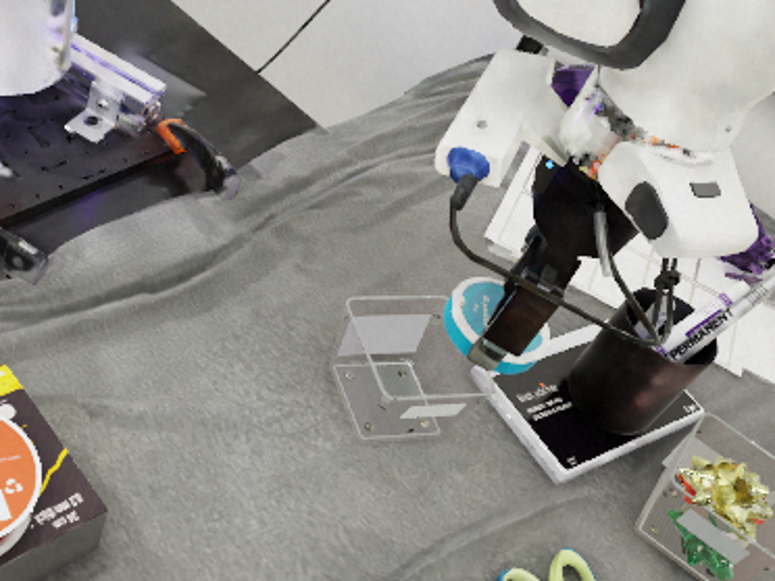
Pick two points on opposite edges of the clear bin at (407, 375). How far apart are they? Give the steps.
True size ≈ 11.5 cm
Opposite edges: (406, 296), (417, 438)
Apparent size = sqrt((417 - 406)^2 + (438 - 296)^2) = 142 px
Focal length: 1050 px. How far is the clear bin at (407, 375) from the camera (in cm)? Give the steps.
Depth = focal length * true size / apparent size = 1050 * 11.5 / 142 = 85.0 cm
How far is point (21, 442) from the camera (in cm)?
65.1
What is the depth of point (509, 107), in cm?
64.5
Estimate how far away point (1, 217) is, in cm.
87.8
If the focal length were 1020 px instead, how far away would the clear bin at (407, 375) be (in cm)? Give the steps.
Depth = focal length * true size / apparent size = 1020 * 11.5 / 142 = 82.6 cm
